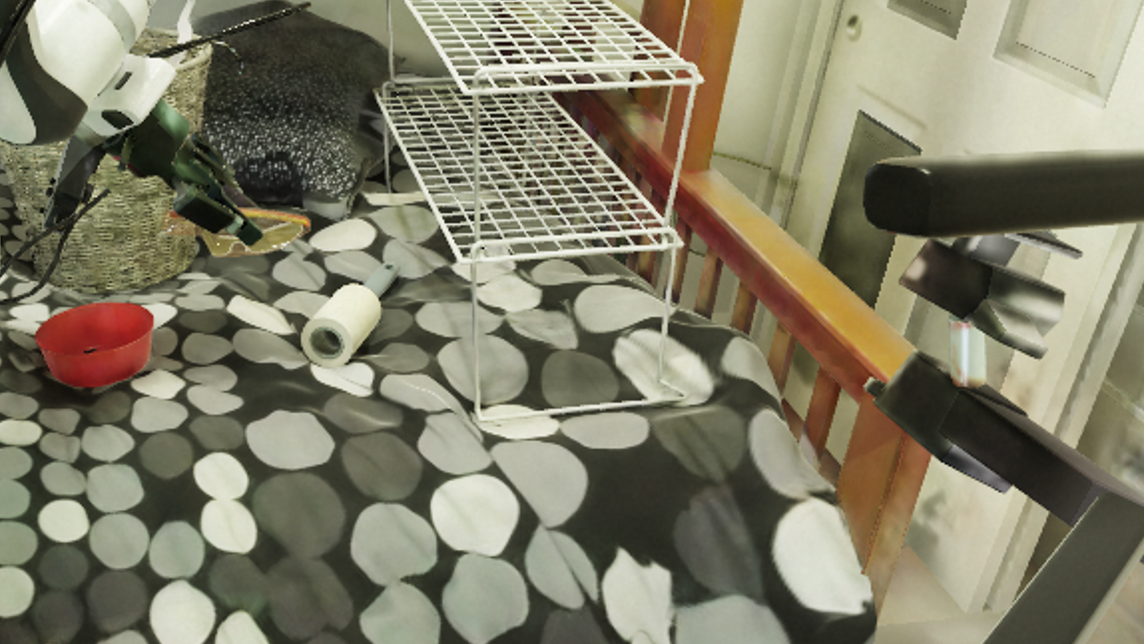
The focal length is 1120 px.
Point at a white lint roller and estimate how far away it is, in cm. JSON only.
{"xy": [333, 345], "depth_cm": 127.1}
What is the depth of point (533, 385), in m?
1.253
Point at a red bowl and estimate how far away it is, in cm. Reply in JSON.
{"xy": [124, 327], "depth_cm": 122.8}
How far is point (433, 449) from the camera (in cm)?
112.1
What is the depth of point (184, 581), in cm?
99.3
